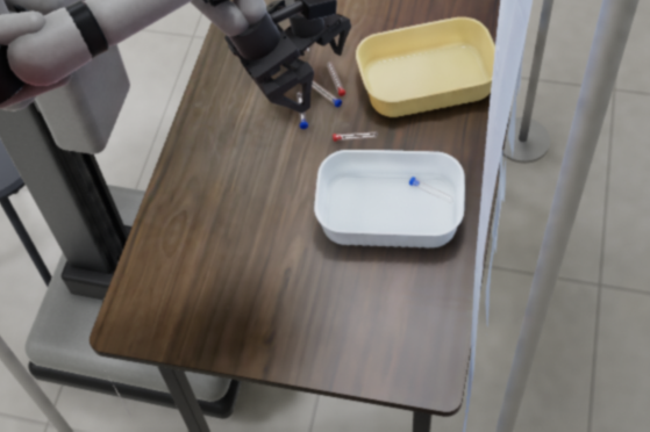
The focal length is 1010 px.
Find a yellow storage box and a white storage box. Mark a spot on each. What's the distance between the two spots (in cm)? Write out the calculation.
Yellow storage box: at (440, 76), depth ~ 186.3 cm
White storage box: at (377, 185), depth ~ 174.0 cm
Difference in the image plane ~ 23.6 cm
Depth difference = 186.3 - 174.0 = 12.3 cm
Straight-line distance = sqrt(difference in the image plane**2 + depth difference**2) = sqrt(23.6**2 + 12.3**2) = 26.6 cm
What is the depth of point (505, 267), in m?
2.449
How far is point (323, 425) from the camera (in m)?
2.268
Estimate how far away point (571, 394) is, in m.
2.256
